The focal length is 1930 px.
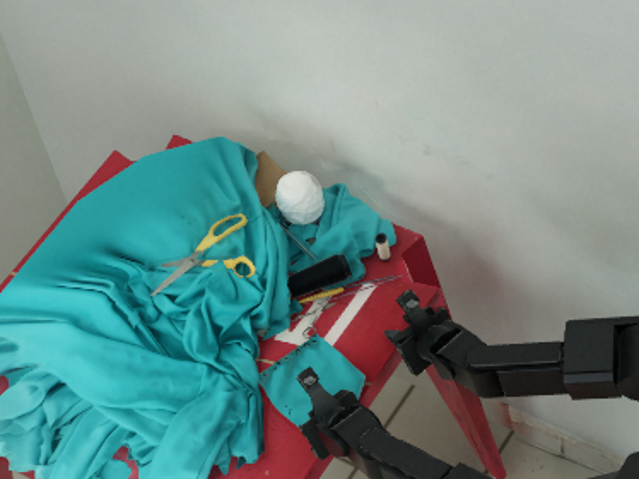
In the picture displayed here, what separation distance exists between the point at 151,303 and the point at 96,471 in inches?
11.87

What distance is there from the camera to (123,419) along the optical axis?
3.13 m

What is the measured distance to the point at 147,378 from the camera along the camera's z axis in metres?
3.18

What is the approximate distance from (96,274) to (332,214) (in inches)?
16.71

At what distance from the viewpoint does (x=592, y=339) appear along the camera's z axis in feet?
9.60

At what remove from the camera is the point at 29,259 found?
3407mm

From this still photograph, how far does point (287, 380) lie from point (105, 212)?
1.624 feet

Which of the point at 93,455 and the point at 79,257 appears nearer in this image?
the point at 93,455

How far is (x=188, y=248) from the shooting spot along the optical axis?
324.8 centimetres

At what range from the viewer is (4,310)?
10.907 feet

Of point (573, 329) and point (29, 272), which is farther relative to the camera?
point (29, 272)

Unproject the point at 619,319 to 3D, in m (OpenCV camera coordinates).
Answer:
(0.453, 0.120, 2.932)

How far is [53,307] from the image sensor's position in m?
3.25

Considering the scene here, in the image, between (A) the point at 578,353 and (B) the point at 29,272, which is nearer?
(A) the point at 578,353

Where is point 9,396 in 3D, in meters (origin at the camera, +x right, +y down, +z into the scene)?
(-0.521, 0.263, 3.226)

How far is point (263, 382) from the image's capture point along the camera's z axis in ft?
10.43

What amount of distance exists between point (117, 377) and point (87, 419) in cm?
8.5
